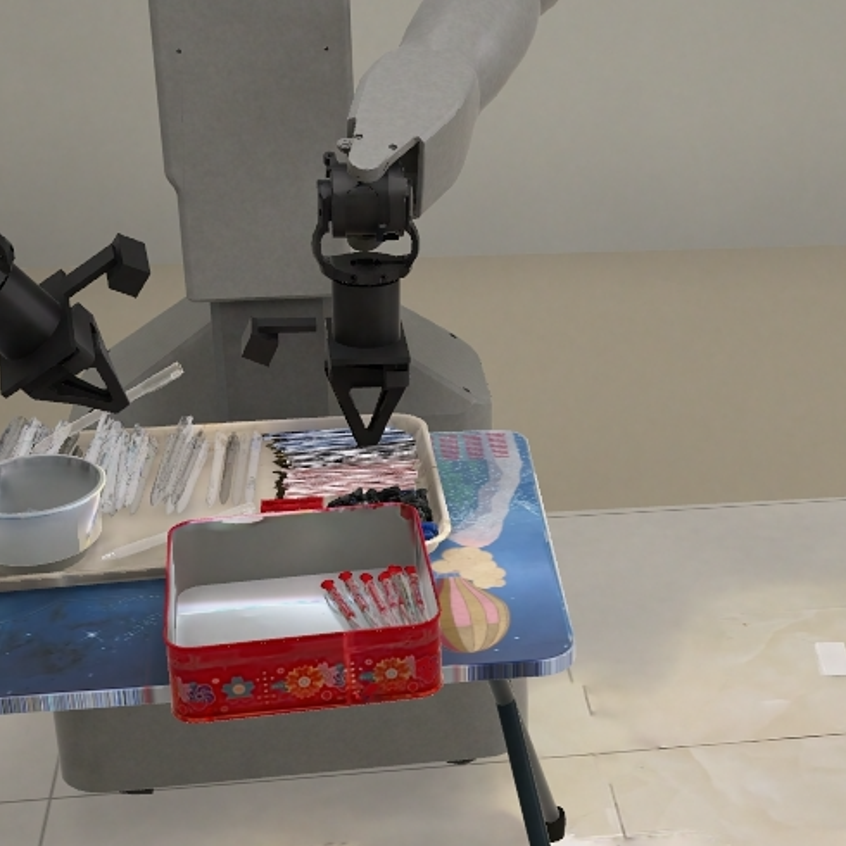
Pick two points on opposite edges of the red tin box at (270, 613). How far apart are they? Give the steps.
True size: about 19.4 cm
Edge pixels: (164, 624), (438, 597)
Size in the image = sqrt((438 - 164)^2 + (624 - 597)^2) = 275 px
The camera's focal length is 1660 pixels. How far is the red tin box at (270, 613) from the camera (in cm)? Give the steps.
Distance from the camera = focal length * true size / size in the image = 1660 * 19.4 / 275 = 117.1 cm
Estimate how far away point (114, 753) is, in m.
1.71
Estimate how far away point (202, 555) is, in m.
1.29
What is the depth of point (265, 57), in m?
1.57
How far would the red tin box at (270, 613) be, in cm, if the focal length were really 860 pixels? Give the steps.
Distance from the camera = focal length * true size / size in the image = 860 * 19.4 / 275 = 60.7 cm
